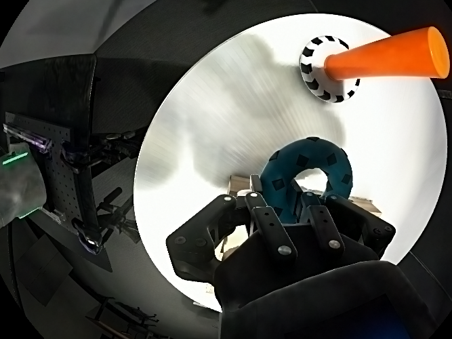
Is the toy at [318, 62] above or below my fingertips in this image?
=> above
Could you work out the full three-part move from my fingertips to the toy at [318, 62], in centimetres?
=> right: 7.8 cm, then up: 13.8 cm, then forward: 8.4 cm
